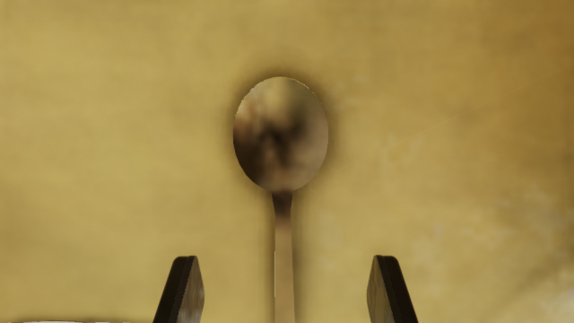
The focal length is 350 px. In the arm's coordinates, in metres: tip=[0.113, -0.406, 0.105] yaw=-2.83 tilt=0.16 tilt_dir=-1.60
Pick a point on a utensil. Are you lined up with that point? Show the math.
Utensil: at (299, 129)
Where the gripper would land: (281, 218)
Offset right in the picture ≈ 0.007 m
Offset up in the picture ≈ 0.034 m
Picture right, in the arm's axes = (cos(yaw), sin(yaw)) = (cos(-2.83), sin(-2.83)) = (-0.952, -0.307)
Picture up, in the arm's axes = (-sin(yaw), cos(yaw)) = (0.307, -0.952)
Move = offset right · picture right + offset up · picture up = 0.007 · (-0.952, -0.307) + 0.034 · (0.307, -0.952) = (0.004, -0.035) m
Target = tip + move = (0.113, -0.406) + (0.004, -0.035) = (0.117, -0.441) m
Length of the move = √(0.004² + (-0.035)²) = 0.035 m
Lined up (within 0.02 m)? 0.035 ≥ 0.02, so no
